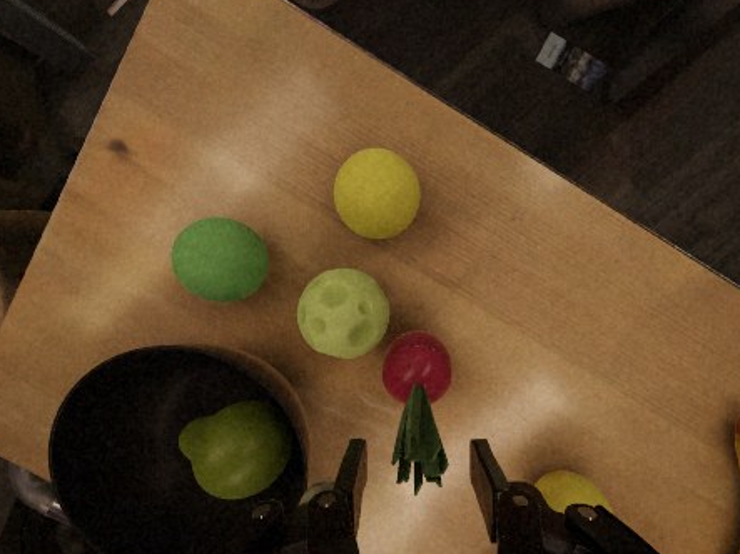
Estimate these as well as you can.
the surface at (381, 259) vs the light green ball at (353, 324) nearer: The light green ball at (353, 324)
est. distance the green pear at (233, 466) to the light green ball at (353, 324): 12.2 cm
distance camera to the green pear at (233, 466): 20.7 cm
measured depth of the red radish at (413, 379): 19.8 cm
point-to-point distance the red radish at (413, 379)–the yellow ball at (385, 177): 12.8 cm
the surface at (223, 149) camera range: 27.2 cm
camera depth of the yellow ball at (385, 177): 19.8 cm
